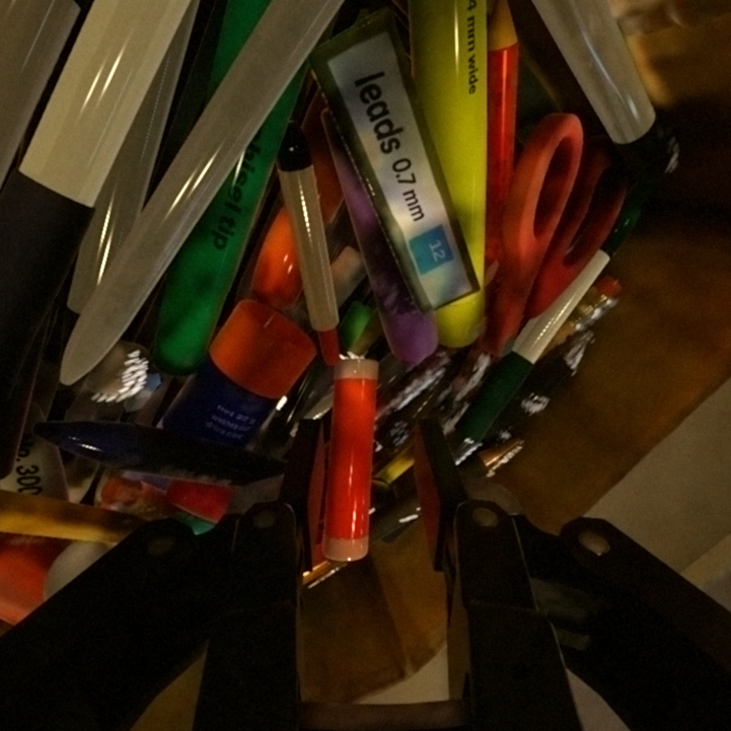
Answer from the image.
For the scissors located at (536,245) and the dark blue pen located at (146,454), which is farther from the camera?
scissors

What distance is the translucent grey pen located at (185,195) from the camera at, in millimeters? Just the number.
68

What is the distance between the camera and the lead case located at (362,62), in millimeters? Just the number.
69

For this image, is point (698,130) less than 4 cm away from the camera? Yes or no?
no

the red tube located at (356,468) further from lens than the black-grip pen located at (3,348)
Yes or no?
yes

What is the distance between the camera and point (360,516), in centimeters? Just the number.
13.1

